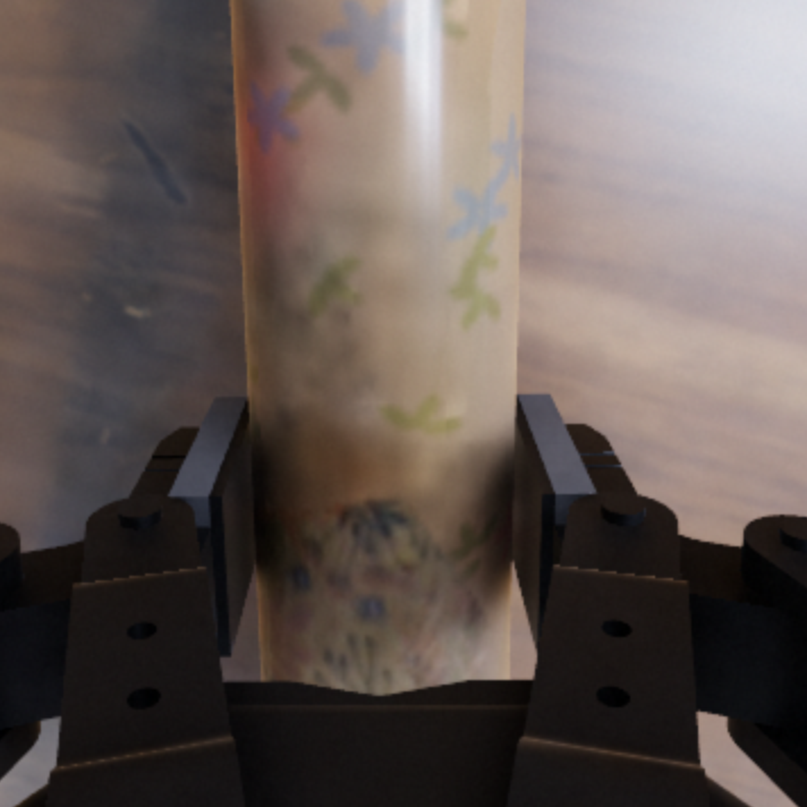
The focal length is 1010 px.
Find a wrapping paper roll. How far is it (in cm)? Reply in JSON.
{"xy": [400, 481], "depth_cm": 12.8}
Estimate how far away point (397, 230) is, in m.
0.12
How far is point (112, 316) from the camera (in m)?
0.20
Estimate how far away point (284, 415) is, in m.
0.13
